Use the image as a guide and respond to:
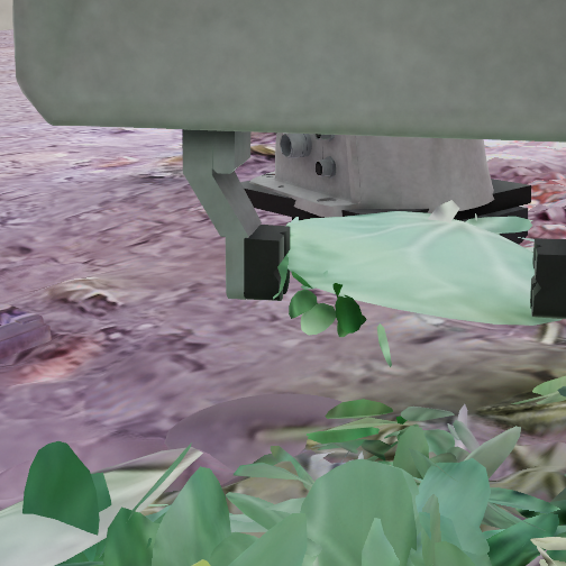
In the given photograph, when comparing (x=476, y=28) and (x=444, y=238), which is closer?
(x=476, y=28)

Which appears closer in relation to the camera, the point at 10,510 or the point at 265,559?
the point at 265,559

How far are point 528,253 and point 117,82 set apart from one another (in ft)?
0.461

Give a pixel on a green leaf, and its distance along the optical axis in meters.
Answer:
[450,286], 0.296 meters

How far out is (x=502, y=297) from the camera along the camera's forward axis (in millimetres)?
300

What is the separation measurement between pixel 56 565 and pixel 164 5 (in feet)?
0.731

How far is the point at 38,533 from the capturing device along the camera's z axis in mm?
399

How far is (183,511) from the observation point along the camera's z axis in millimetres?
412

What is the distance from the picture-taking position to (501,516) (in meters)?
0.424

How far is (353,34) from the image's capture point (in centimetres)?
25.8

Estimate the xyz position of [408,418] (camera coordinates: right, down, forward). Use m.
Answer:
(0.062, 0.067, 0.544)

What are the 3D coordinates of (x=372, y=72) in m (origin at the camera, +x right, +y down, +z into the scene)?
(0.021, -0.050, 0.259)

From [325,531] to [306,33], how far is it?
219mm

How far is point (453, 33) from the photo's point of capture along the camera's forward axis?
0.833ft

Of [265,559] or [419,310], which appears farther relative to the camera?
[265,559]

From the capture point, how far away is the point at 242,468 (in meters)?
0.510

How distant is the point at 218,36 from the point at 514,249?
12.5 cm

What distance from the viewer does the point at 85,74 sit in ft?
0.890
